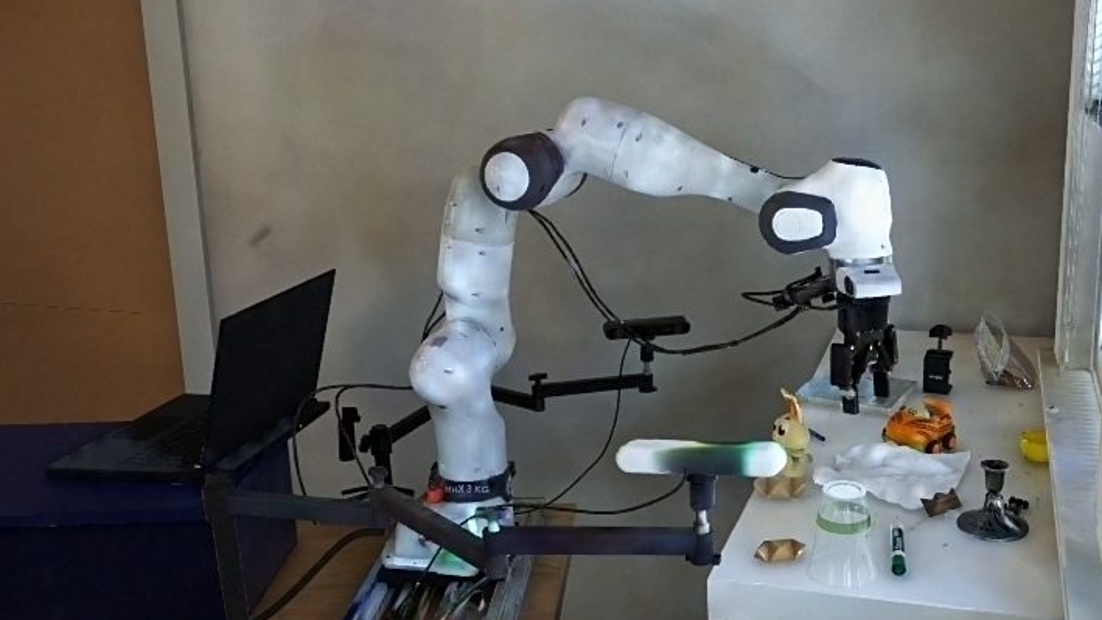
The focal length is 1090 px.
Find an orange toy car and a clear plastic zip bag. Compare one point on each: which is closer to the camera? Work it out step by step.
Orange toy car: pixel (910, 428), depth ≈ 169.3 cm
Clear plastic zip bag: pixel (997, 348), depth ≈ 208.4 cm
Depths: 169.3 < 208.4
Closer: orange toy car
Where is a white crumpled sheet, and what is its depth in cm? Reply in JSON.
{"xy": [900, 477], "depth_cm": 161.3}
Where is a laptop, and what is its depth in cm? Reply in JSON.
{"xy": [196, 437], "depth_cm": 177.8}
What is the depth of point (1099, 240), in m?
1.805
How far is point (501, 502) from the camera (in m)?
1.752
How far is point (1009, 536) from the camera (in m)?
1.429
